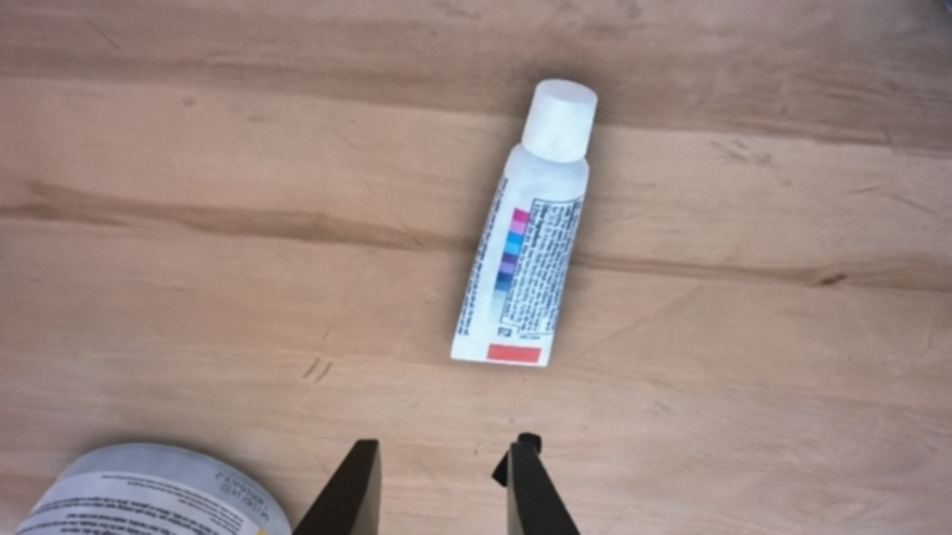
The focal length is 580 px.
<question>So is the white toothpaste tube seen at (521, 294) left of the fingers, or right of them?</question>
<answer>Right.</answer>
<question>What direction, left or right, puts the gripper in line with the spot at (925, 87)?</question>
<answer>Right.</answer>
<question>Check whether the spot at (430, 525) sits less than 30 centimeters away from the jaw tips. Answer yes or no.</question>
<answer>Yes.</answer>
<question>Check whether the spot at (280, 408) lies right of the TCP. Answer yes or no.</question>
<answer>No.</answer>
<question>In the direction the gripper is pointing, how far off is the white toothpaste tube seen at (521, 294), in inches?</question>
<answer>2.7 inches.</answer>
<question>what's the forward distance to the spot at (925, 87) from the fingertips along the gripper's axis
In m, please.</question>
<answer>0.076 meters.</answer>
